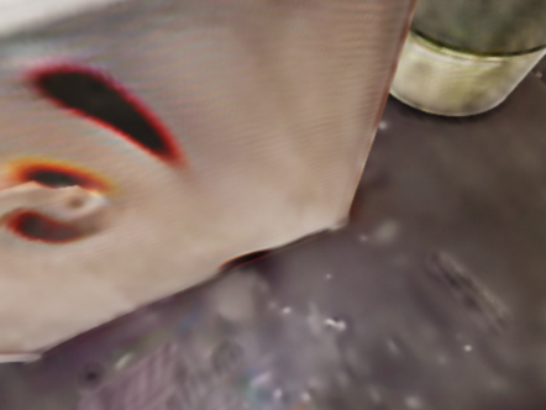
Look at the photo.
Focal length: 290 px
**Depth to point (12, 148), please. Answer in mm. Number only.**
91

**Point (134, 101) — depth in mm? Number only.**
94

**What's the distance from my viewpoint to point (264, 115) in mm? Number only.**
122

